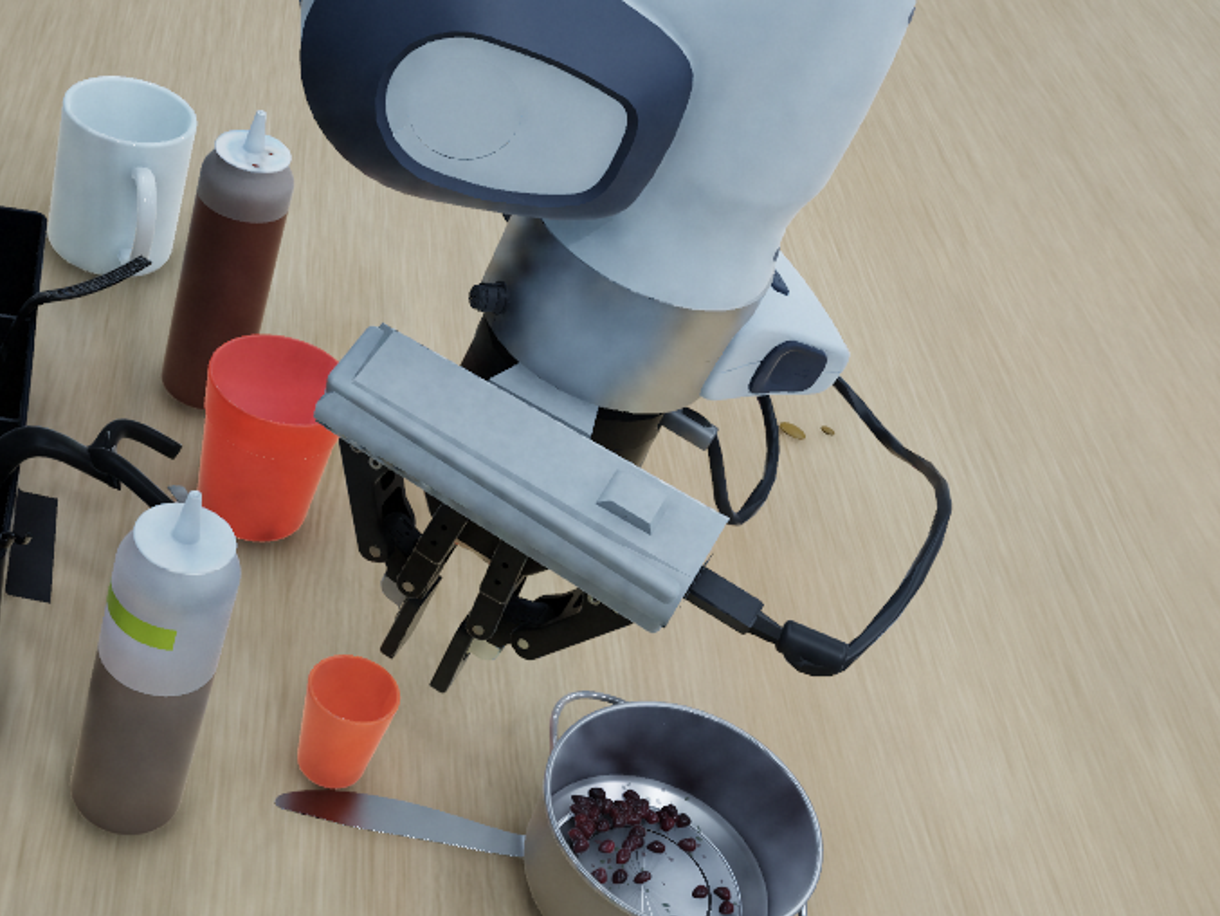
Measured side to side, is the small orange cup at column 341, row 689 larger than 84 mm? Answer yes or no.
no

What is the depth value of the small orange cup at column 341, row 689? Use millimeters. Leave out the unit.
796

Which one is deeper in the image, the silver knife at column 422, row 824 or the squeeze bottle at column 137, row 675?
silver knife

